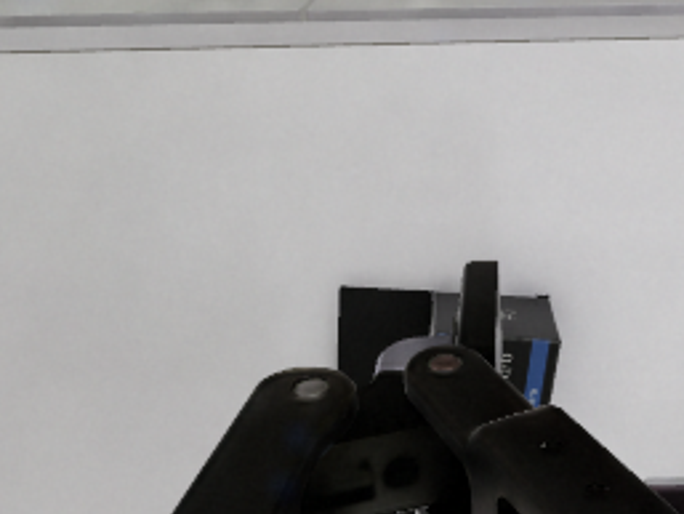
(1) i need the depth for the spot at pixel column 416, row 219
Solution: Around 276 mm.
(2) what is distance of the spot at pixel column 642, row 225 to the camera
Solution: 267 mm or so.
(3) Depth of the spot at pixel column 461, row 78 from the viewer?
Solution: 254 mm or so.
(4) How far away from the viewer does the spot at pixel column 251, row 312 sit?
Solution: 298 mm or so.
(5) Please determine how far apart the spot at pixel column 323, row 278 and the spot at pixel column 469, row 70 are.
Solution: Roughly 85 mm in a straight line.
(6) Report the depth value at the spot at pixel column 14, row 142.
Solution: The depth is 280 mm.
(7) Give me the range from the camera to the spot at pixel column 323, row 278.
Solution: Approximately 289 mm.
